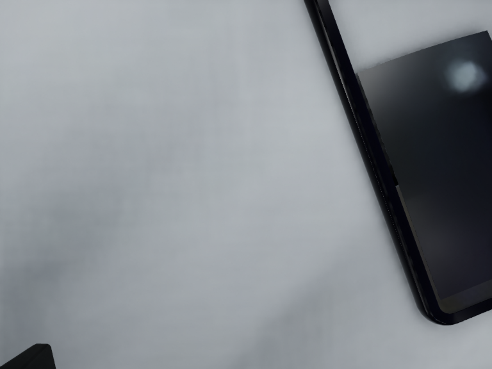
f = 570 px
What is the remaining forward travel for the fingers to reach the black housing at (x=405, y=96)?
9.4 centimeters.
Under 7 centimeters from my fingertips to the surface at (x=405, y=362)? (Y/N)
N.
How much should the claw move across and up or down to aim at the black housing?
Right 4.5 centimeters, up 2.6 centimeters.
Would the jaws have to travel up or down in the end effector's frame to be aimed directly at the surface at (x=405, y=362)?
Down.
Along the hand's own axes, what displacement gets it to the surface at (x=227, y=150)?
Left 1.4 centimeters, up 0.9 centimeters, forward 8.9 centimeters.
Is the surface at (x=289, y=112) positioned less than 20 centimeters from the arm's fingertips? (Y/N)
Y.
